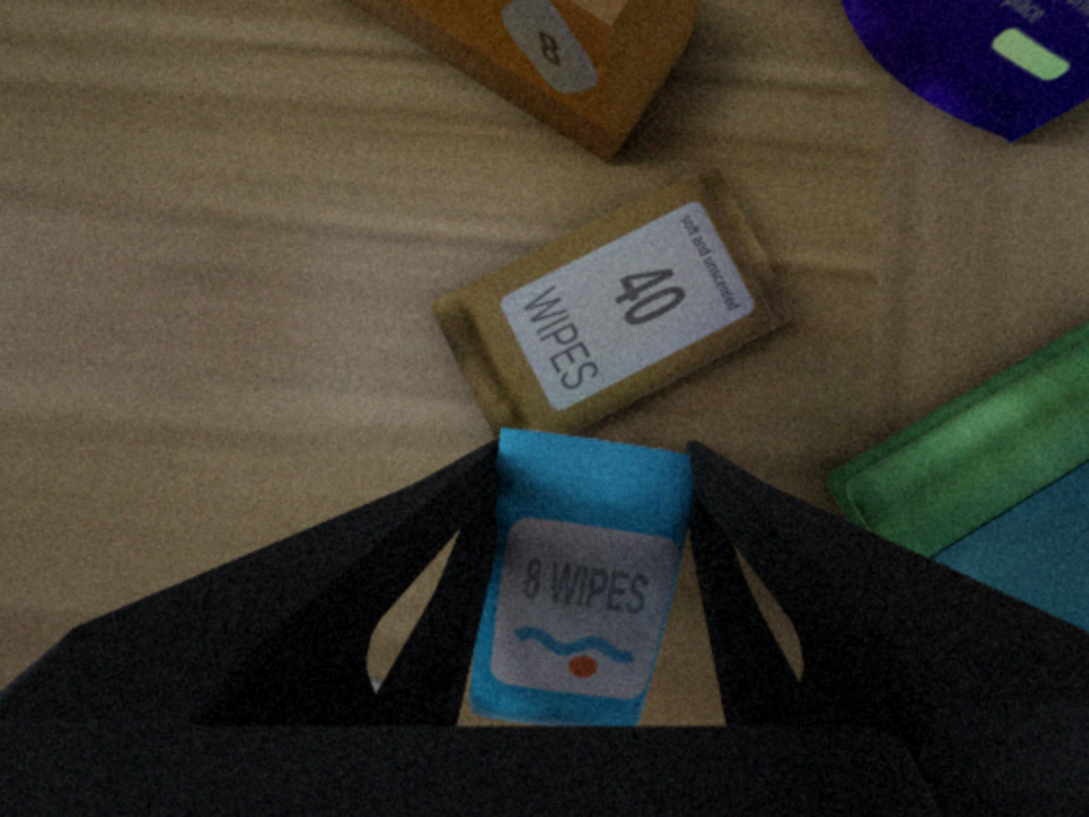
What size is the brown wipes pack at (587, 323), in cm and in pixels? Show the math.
Physical size ≈ 13.4 cm
Endpoints: (467, 384), (756, 240)
Size in pixels = sqrt((756 - 467)^2 + (384 - 240)^2) = 323 px
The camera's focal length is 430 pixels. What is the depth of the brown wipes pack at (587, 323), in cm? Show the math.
Distance from the camera = focal length * physical size / size in pixels = 430 * 13.4 / 323 = 17.8 cm
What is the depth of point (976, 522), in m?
0.16
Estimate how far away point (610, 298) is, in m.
0.16
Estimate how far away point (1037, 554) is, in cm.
15.6
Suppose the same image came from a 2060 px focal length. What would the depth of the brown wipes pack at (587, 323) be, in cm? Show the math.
Distance from the camera = focal length * physical size / size in pixels = 2060 * 13.4 / 323 = 85.5 cm
